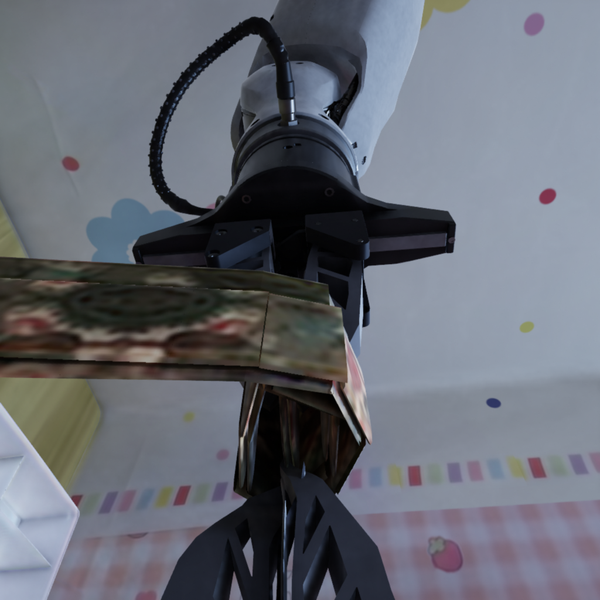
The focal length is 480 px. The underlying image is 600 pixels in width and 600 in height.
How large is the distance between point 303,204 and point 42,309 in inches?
5.11

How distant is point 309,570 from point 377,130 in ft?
1.024

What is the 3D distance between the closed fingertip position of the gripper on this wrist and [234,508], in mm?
564

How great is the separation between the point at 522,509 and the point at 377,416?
23.4 centimetres

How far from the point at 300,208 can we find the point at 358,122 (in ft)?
0.440

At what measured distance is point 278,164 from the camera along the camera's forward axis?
21.6cm

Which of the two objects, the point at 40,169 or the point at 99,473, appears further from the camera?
the point at 99,473

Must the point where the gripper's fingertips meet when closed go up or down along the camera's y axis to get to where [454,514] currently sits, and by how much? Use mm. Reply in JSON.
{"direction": "down", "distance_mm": 221}

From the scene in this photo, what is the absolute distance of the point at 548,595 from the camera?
0.511 m

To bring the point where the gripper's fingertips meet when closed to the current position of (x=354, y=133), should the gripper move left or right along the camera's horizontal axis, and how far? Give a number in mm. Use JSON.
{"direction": "right", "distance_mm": 41}

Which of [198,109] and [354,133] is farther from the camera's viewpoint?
[198,109]

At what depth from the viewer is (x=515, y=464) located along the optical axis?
63.6cm

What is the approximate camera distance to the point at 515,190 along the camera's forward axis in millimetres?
621

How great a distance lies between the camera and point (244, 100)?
12.94 inches

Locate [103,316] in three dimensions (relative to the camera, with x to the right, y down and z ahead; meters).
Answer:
(-0.048, 0.004, 0.117)

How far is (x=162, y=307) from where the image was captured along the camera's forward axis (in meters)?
0.121

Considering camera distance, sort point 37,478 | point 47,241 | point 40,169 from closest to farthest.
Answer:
point 37,478, point 40,169, point 47,241

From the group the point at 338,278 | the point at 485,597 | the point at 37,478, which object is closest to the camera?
the point at 338,278

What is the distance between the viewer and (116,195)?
63.3 cm

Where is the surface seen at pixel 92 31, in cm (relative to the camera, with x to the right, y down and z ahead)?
(-23.1, -29.9, 53.2)

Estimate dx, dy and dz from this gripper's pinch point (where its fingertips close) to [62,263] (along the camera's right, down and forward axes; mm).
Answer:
(-67, -54, 15)

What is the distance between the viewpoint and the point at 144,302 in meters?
0.122

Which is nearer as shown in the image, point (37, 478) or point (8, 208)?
point (37, 478)

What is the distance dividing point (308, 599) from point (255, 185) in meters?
0.164

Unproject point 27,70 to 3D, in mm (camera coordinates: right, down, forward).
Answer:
(-314, -265, 552)

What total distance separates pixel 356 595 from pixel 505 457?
24.85 inches

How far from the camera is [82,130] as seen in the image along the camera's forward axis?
58.5 centimetres
